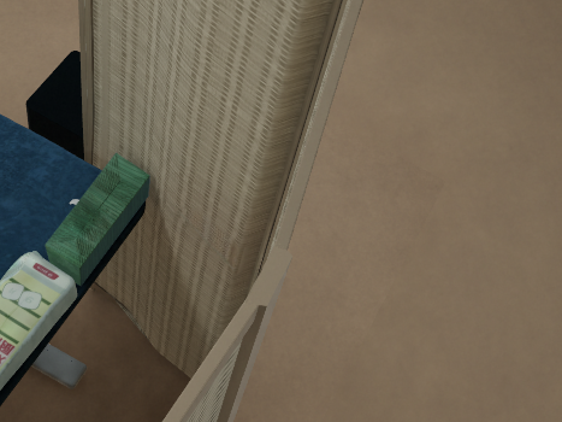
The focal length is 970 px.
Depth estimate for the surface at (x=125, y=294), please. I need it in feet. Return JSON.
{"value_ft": 8.2}

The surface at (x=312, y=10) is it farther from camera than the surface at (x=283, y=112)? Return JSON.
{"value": false}

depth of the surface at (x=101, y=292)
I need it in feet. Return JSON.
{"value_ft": 8.5}

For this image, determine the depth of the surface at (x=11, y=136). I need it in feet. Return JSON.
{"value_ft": 6.5}

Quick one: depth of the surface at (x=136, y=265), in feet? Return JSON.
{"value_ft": 7.6}

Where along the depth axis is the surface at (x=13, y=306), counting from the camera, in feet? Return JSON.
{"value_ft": 5.6}

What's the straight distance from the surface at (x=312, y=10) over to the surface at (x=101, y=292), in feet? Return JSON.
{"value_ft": 5.0}

